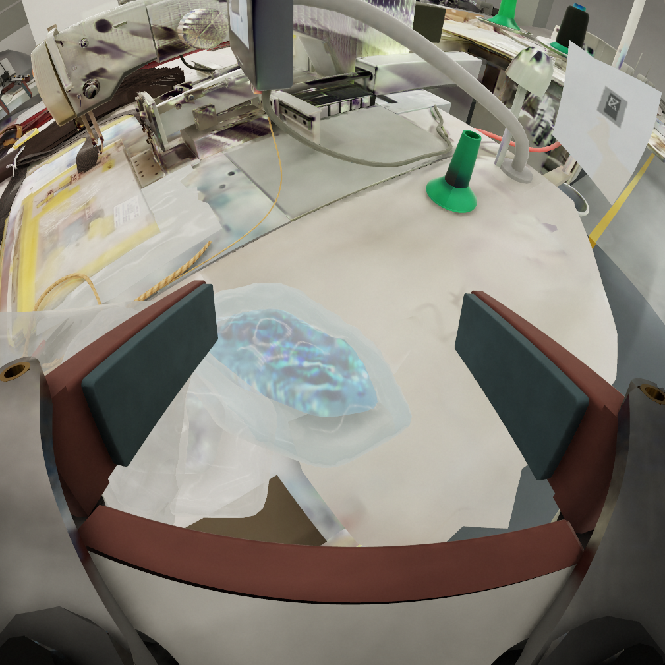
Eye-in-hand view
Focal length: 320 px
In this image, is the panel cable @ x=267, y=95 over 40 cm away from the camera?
nope
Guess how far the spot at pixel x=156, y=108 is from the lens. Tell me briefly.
Close to 30.1 cm.
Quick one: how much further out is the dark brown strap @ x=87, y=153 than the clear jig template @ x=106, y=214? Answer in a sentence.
It's 8.3 cm deeper.
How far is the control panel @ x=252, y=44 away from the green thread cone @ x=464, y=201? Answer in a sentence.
They're about 29.7 cm apart.
